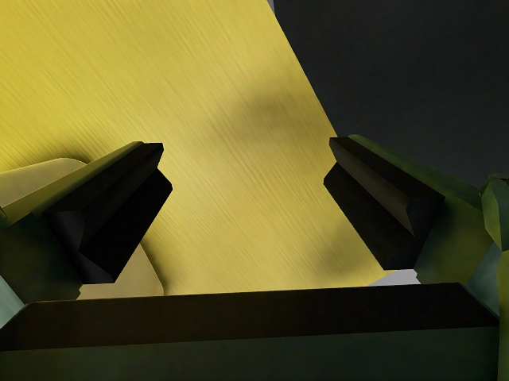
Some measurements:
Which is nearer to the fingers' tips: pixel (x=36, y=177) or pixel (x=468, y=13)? pixel (x=36, y=177)
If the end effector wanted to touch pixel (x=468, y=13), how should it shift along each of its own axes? right by 23.7 cm, up by 9.1 cm, forward by 18.8 cm
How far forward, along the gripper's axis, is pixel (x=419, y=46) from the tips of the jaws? 25.7 cm
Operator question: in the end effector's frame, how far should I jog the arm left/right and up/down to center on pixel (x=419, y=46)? right by 24.2 cm, up by 6.8 cm
